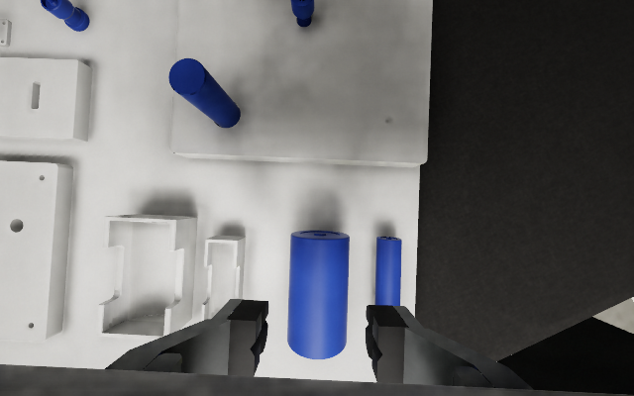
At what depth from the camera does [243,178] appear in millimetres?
135

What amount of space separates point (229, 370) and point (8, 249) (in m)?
0.174

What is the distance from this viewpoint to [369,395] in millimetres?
32

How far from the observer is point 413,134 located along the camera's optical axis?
4.76 inches

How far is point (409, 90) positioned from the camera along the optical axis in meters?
0.121

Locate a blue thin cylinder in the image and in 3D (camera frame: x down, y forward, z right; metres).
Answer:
[389, 246], at (0.027, 0.119, 0.042)

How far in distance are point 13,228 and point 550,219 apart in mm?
344

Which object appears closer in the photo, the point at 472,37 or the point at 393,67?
the point at 393,67

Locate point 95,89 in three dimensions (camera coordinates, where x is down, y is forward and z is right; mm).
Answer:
(-72, 138, -146)

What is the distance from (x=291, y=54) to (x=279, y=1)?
0.108ft

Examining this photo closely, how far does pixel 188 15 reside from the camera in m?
0.124

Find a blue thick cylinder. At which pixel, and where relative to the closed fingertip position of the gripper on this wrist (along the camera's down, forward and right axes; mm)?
(320, 324), offset (11, 15, 2)

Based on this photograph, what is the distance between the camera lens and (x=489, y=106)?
141mm

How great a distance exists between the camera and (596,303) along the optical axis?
0.137 meters

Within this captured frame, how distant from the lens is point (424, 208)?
14.0cm

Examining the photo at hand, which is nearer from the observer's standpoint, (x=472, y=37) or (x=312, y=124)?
(x=312, y=124)

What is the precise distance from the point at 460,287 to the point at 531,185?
83mm

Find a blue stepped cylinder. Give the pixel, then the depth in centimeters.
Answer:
(81,18), 13.5 centimeters

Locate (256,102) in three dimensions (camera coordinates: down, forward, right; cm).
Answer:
(-5.6, 12.2, -3.6)
